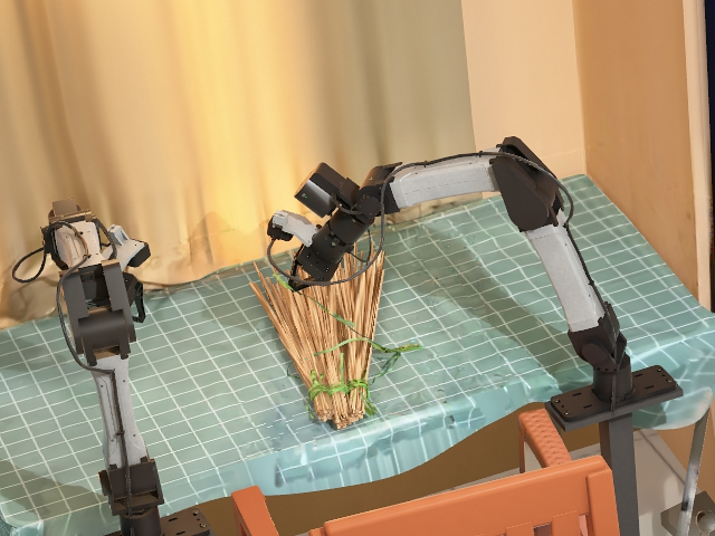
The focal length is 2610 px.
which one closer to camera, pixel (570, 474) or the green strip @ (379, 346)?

Pixel (570, 474).

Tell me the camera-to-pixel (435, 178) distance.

4.07 m.

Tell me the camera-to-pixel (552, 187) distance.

4.07 m.

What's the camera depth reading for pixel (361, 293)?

4.55 m.

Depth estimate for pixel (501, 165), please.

4.00 m.

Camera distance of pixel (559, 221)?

4.07 m.

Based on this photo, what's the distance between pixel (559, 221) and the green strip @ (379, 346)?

0.48 m.

